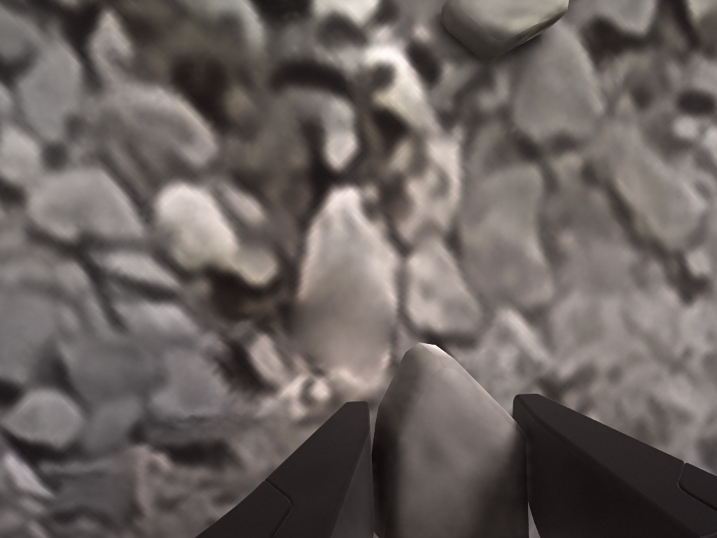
Quick one: depth of the spot at (469, 253)? (Unit: metres) Roughly is fine. 0.16
Which is the far one, the spot at (1, 62) or the spot at (713, 387)? spot at (713, 387)
How far into the scene is the spot at (344, 264), counting from the camera? (Unit: metres) Roughly is fine. 0.16
Tell me how far into the scene the spot at (309, 102) sits, measured from the camera. (Unit: metres) Roughly is fine. 0.15
What depth does the camera see the spot at (514, 260) at? (Unit: metres) Roughly is fine. 0.16
